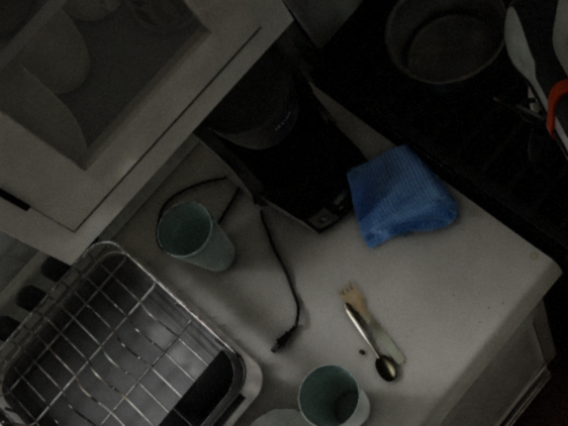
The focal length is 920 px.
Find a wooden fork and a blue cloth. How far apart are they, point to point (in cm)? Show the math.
Wooden fork: at (349, 297), depth ≈ 145.0 cm
Blue cloth: at (406, 188), depth ≈ 148.1 cm
Difference in the image plane ≈ 19.5 cm
Depth difference = 148.1 − 145.0 = 3.1 cm
Total distance = √(difference in the image plane² + depth difference²) = √(19.5² + 3.1²) = 19.7 cm
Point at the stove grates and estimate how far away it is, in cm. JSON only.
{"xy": [552, 230], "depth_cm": 138.1}
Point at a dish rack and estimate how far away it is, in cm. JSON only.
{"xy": [147, 355], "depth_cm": 148.2}
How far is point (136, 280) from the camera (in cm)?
153.1
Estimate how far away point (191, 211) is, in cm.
144.1
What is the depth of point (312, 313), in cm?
145.8
